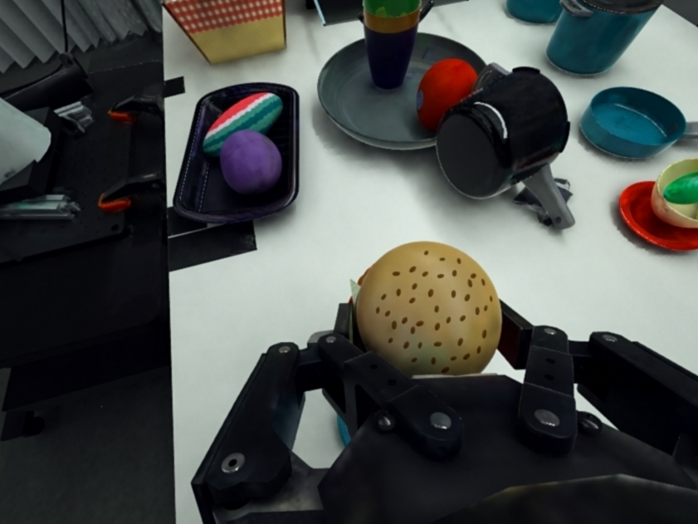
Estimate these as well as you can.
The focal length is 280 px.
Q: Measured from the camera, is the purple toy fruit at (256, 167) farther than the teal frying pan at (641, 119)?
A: No.
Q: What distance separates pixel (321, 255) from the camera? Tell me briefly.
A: I'd estimate 336 millimeters.
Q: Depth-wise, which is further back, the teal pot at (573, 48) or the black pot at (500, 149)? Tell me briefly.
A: Looks like the teal pot.
